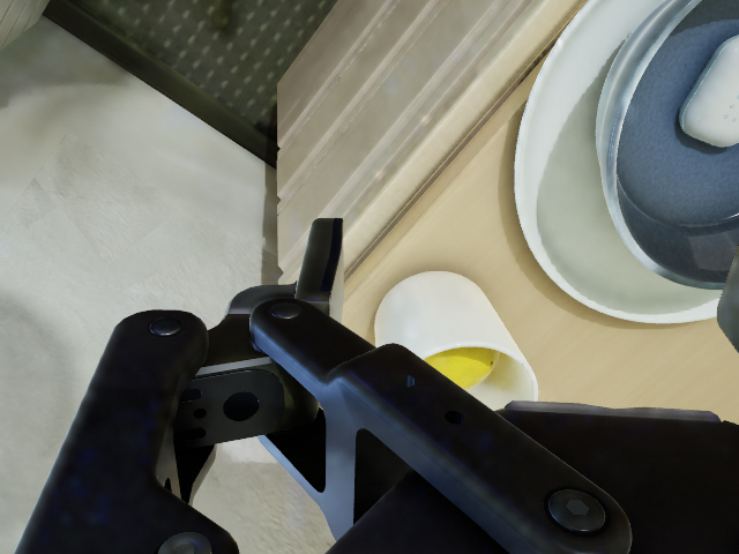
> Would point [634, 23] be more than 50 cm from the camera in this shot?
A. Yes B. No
B
